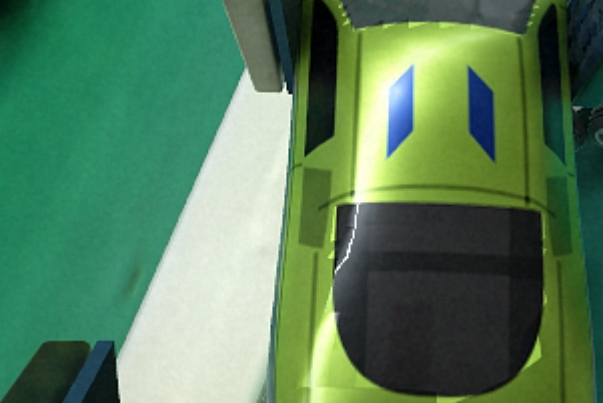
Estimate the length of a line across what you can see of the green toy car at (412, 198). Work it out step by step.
Actual span ~ 5.1 cm
Edges: (284, 198), (578, 198)
Apparent span = 578 - 284 = 294 px
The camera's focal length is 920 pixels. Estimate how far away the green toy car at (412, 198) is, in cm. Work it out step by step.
Distance = focal length * actual span / apparent span = 920 * 5.1 / 294 = 16.0 cm
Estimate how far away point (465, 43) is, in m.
0.159
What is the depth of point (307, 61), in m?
0.172
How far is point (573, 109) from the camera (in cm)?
25.3
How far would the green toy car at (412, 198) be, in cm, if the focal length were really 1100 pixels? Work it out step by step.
Distance = focal length * actual span / apparent span = 1100 * 5.1 / 294 = 19.1 cm
